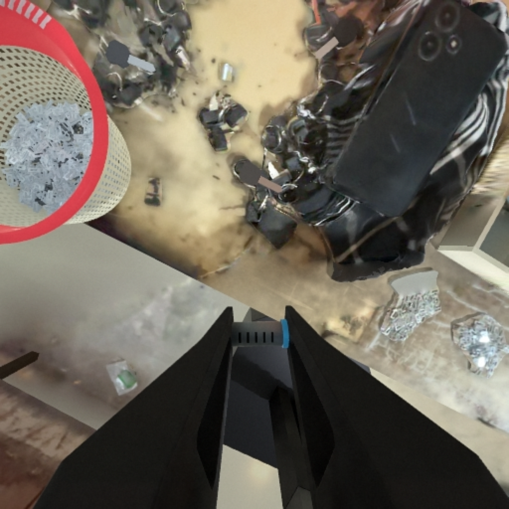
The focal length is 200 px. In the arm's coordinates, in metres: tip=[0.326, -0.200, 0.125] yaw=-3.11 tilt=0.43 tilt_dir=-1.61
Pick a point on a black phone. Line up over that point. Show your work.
Black phone: at (453, 57)
Spot straight below the gripper: (253, 279)
Gap right in the image ≈ 0.165 m
Gap up in the image ≈ 0.189 m
Image right, in the arm's axes = (cos(yaw), sin(yaw)) = (cos(-3.11), sin(-3.11)) = (-1.000, -0.032)
Image up, in the arm's axes = (-sin(yaw), cos(yaw)) = (0.032, -1.000)
Move = gap right · image right + gap up · image up = 0.165 · (-1.000, -0.032) + 0.189 · (0.032, -1.000) = (-0.159, -0.194) m
New position = tip + move = (0.326, -0.200) + (-0.159, -0.194) = (0.167, -0.394) m
Distance to move = √((-0.159)² + (-0.194)²) = 0.251 m
Lined up before the move (within 0.02 m)? 0.251 ≥ 0.02, so no
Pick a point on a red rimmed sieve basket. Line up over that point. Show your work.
Red rimmed sieve basket: at (57, 45)
Spot straight below the gripper: (253, 279)
Gap right in the image ≈ -0.126 m
Gap up in the image ≈ 0.167 m
Image right, in the arm's axes = (cos(yaw), sin(yaw)) = (cos(-3.11), sin(-3.11)) = (-1.000, -0.032)
Image up, in the arm's axes = (-sin(yaw), cos(yaw)) = (0.032, -1.000)
Move = gap right · image right + gap up · image up = -0.126 · (-1.000, -0.032) + 0.167 · (0.032, -1.000) = (0.131, -0.163) m
New position = tip + move = (0.326, -0.200) + (0.131, -0.163) = (0.457, -0.363) m
Distance to move = √(0.131² + (-0.163)²) = 0.209 m
Lined up before the move (within 0.02 m)? 0.209 ≥ 0.02, so no
